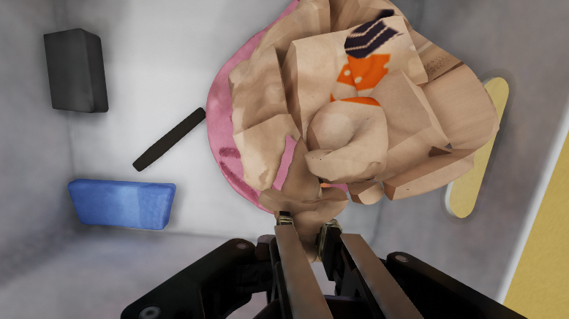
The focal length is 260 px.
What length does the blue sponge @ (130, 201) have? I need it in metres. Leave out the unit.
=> 0.108
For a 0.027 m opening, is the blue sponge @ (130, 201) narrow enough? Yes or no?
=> No
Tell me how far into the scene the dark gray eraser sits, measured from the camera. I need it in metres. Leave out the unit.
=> 0.250
